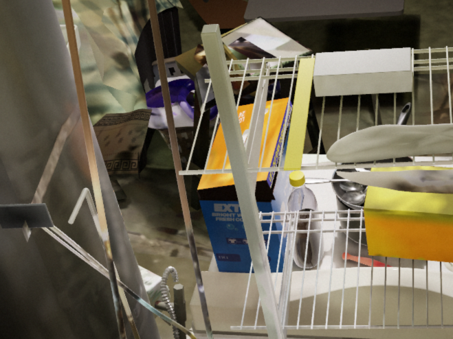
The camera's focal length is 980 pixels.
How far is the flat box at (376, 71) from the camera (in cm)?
156.8
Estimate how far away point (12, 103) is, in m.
1.640
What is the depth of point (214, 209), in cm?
214.6
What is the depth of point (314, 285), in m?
2.055
